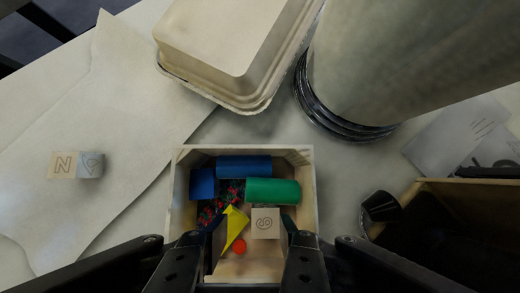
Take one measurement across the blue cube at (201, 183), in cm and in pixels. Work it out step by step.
Actual span ≈ 3.3 cm
Opposite edges: (188, 185), (219, 182)
Span in pixels = √((219 - 188)² + (185 - 182)²) = 31 px
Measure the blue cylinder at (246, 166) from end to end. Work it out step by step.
Actual span ≈ 6.0 cm
Opposite edges: (216, 166), (272, 166)
Span in pixels = 272 - 216 = 56 px
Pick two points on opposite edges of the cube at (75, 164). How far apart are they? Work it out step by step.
Actual span ≈ 2.9 cm
Opposite edges: (75, 151), (75, 178)
Span in pixels = 178 - 151 = 27 px
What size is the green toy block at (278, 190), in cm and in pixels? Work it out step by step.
Actual span ≈ 5.8 cm
Opposite edges: (245, 189), (300, 192)
Span in pixels = √((300 - 245)² + (192 - 189)²) = 55 px
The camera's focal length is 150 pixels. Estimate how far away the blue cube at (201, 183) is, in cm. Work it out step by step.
Depth = focal length × actual span / span in pixels = 150 × 3.3 / 31 = 16.0 cm
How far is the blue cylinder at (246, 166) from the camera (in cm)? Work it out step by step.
Depth = focal length × actual span / span in pixels = 150 × 6.0 / 56 = 16.1 cm
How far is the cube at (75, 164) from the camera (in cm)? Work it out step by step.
Depth = focal length × actual span / span in pixels = 150 × 2.9 / 27 = 16.1 cm
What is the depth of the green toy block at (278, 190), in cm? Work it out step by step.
Depth = focal length × actual span / span in pixels = 150 × 5.8 / 55 = 15.8 cm
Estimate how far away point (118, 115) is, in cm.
20.8
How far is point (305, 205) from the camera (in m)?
0.155
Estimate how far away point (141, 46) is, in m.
0.215
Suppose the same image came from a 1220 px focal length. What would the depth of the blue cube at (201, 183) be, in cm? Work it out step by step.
Depth = focal length × actual span / span in pixels = 1220 × 3.3 / 31 = 129.9 cm
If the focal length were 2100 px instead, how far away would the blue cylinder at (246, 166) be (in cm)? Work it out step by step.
Depth = focal length × actual span / span in pixels = 2100 × 6.0 / 56 = 225.0 cm
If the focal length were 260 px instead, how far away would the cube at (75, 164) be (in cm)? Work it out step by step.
Depth = focal length × actual span / span in pixels = 260 × 2.9 / 27 = 27.9 cm
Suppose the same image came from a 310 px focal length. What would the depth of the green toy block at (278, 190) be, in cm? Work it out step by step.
Depth = focal length × actual span / span in pixels = 310 × 5.8 / 55 = 32.7 cm
